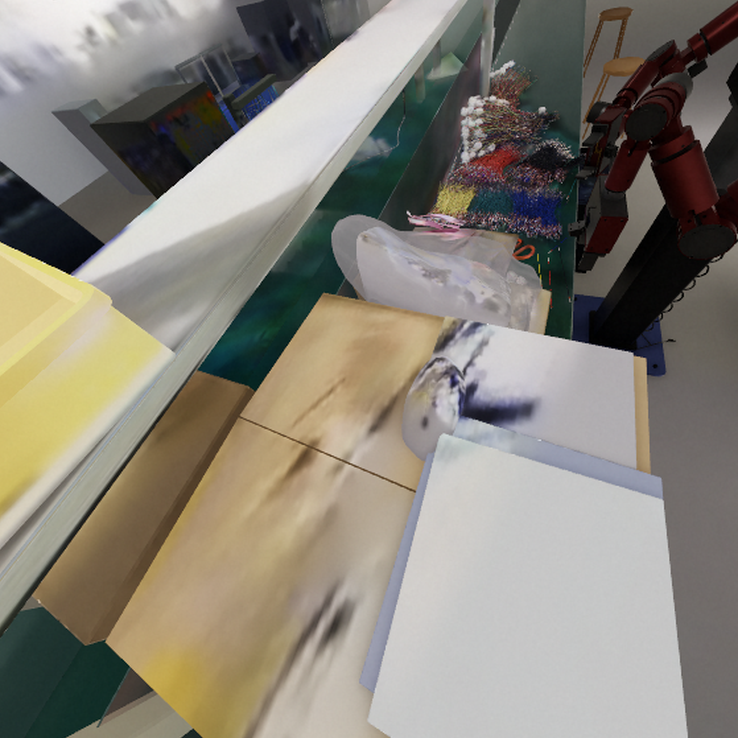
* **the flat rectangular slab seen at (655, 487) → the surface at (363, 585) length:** 0.255 m
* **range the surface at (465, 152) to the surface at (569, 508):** 1.276 m
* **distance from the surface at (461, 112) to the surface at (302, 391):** 1.334 m
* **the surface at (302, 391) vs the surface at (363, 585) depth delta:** 0.093 m
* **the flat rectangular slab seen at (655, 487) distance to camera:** 0.238 m
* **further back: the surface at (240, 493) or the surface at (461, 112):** the surface at (461, 112)
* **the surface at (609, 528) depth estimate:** 0.234 m
